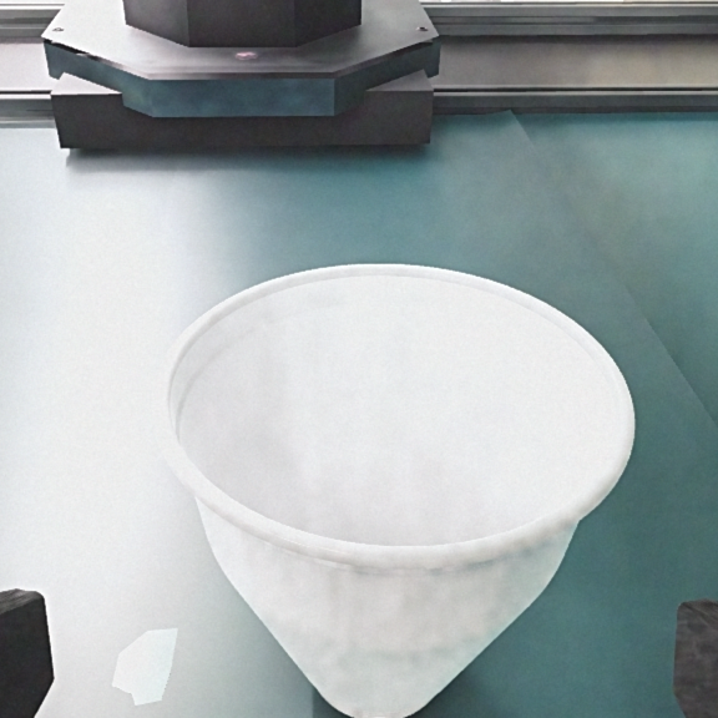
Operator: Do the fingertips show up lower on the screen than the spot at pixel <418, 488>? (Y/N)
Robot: Y.
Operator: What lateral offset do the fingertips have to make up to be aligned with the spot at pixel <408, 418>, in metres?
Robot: 0.013 m right, approximately.
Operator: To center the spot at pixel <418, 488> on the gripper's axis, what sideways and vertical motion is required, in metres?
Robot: It's 0.015 m right and 0.024 m down in the gripper's frame.
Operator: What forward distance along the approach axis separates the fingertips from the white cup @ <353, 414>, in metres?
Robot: Still 0.096 m.
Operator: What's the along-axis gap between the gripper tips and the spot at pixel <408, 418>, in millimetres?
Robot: Estimated 96 mm.
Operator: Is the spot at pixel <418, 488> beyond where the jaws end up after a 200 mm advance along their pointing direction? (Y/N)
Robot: N
